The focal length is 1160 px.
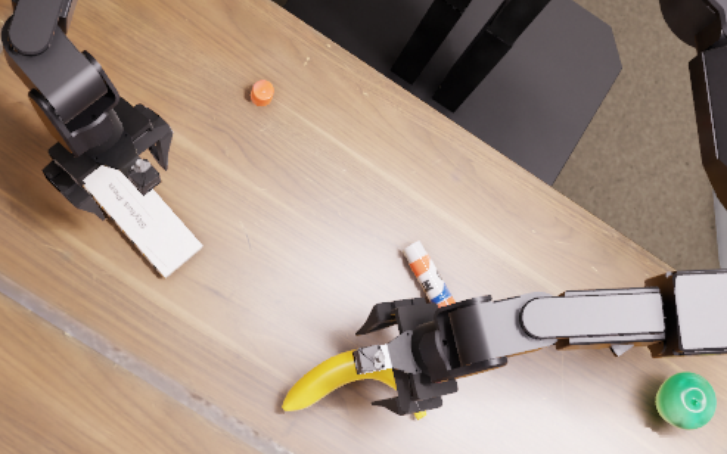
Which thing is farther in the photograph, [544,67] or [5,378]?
[544,67]

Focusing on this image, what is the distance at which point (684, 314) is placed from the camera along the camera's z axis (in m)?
1.17

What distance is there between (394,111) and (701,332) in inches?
19.56

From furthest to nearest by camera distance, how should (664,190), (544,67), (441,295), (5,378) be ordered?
1. (664,190)
2. (544,67)
3. (441,295)
4. (5,378)

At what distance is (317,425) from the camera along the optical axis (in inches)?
53.95

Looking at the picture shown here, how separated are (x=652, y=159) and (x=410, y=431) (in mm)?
1296

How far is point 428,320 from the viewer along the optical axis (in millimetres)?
1282

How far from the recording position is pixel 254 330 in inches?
54.29

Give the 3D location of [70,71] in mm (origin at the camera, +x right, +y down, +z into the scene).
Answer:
(-297, -157, 1169)

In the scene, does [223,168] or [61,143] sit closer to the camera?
[61,143]

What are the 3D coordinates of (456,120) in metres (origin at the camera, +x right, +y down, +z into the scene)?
(0.174, -0.200, 2.162)

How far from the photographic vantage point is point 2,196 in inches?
53.35

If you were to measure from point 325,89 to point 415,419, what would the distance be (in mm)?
425

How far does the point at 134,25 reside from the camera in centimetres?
142.8

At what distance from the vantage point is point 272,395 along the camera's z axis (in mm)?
1367

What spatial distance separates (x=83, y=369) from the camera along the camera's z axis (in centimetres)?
133.3

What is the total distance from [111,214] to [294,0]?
90.4cm
